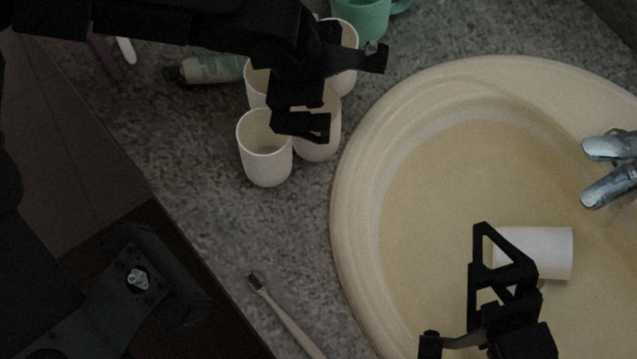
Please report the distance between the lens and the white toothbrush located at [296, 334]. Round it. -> About 1.6 m.
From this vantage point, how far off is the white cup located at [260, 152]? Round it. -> About 1.7 m.
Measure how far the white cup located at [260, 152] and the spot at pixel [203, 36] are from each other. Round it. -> About 0.3 m.
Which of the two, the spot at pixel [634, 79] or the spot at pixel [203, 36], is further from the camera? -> The spot at pixel [634, 79].
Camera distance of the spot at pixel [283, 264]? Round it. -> About 1.6 m.
